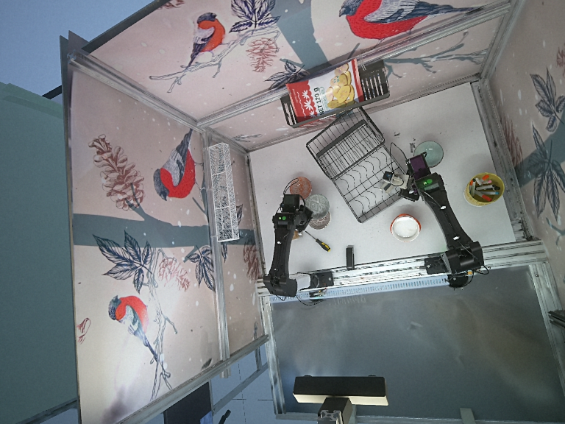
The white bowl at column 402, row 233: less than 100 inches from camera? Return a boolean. True
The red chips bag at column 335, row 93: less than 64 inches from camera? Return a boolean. True
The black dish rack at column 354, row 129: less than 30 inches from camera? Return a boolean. False
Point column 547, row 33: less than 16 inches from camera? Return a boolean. False
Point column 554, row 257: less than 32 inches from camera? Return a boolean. False
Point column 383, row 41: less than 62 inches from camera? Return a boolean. True
